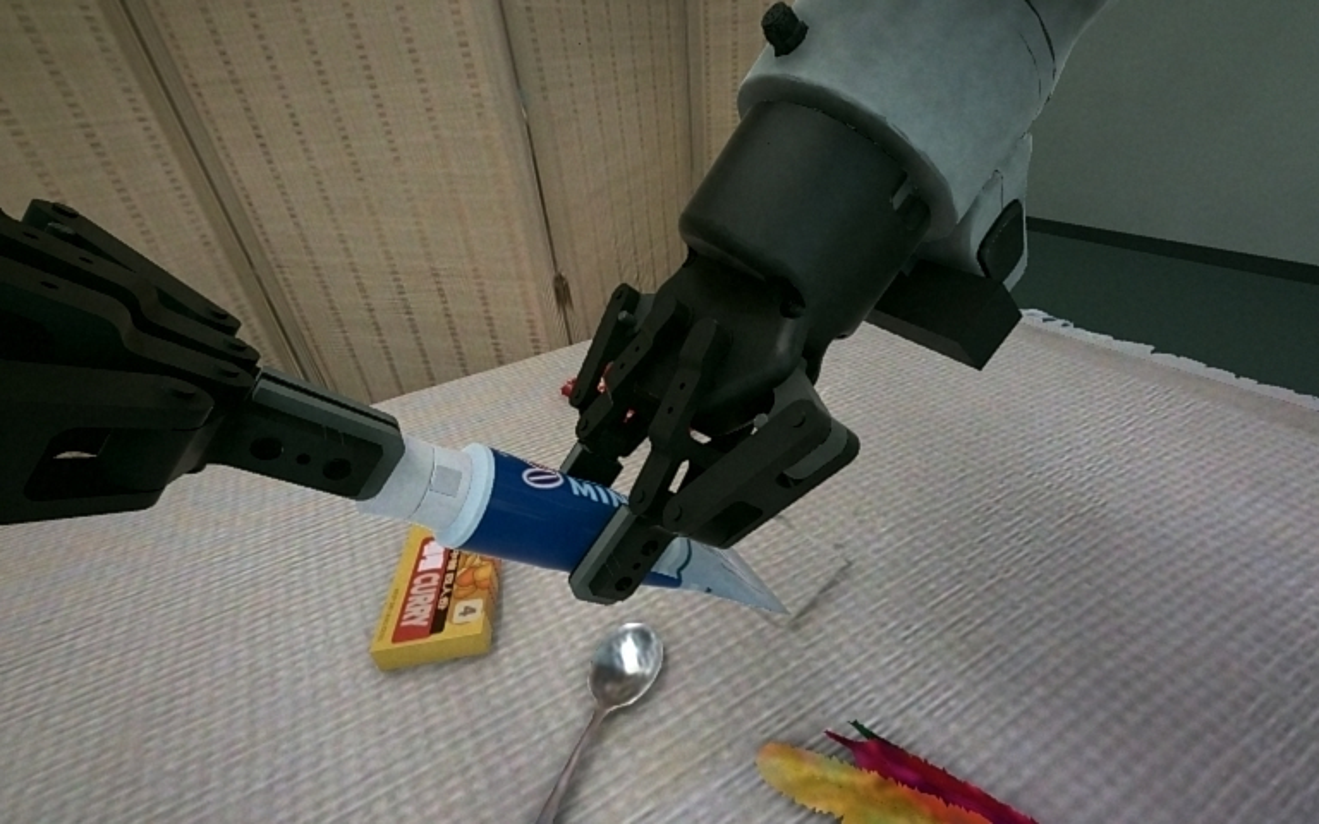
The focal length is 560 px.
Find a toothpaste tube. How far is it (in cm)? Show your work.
Location: (548, 519)
Edge pixels: (391, 472), (594, 539)
Apparent span = √((594 - 391)² + (539 - 472)²) = 214 px
Actual span ≈ 7.1 cm
Depth = focal length · actual span / apparent span = 560 · 7.1 / 214 = 18.6 cm
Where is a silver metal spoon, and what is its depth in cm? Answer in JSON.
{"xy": [617, 661], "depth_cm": 34.3}
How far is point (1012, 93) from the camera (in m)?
0.158
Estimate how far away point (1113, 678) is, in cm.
31.1
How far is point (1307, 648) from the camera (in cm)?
31.7
